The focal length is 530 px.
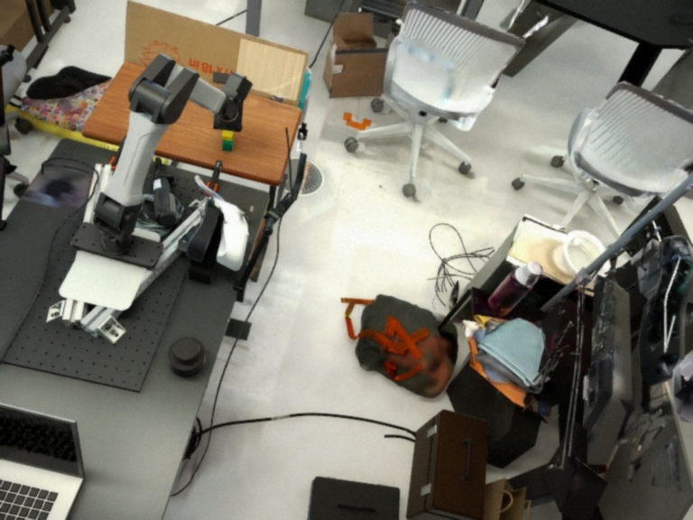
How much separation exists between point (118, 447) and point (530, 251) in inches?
57.72

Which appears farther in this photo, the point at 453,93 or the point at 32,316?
the point at 453,93

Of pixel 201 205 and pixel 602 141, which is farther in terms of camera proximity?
pixel 602 141

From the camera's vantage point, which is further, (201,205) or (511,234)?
(511,234)

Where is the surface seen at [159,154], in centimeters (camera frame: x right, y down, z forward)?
(-55.6, -31.2, 156.6)

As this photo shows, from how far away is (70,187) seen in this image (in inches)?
55.08

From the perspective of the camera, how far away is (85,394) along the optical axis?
1.129 m

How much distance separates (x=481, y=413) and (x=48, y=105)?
2.288 metres

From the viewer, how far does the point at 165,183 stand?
1.407 metres

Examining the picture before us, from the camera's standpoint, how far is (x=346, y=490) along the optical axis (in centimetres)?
177.8

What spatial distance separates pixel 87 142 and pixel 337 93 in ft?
4.293

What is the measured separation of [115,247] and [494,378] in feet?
3.900

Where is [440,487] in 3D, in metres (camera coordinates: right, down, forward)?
(0.296, 0.714, 1.652)

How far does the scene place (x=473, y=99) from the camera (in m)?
2.337

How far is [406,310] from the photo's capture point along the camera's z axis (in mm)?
2196

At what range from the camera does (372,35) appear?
2.874 meters

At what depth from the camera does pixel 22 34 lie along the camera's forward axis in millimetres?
2631
